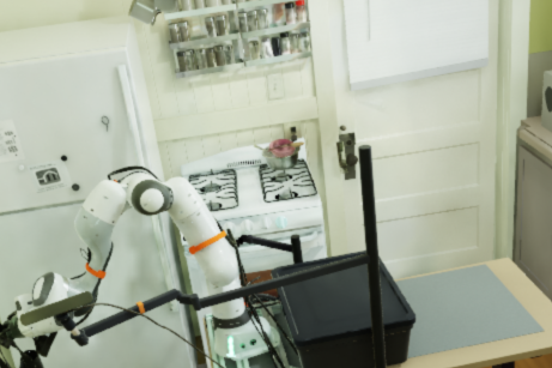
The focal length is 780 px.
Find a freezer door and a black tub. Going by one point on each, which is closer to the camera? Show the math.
Freezer door: pixel (37, 138), depth ≈ 280.7 cm
Black tub: pixel (320, 367), depth ≈ 245.2 cm
Comparison: 245.2 < 280.7
Answer: black tub
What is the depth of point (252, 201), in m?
3.405
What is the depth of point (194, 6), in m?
3.450
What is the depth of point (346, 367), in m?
2.470
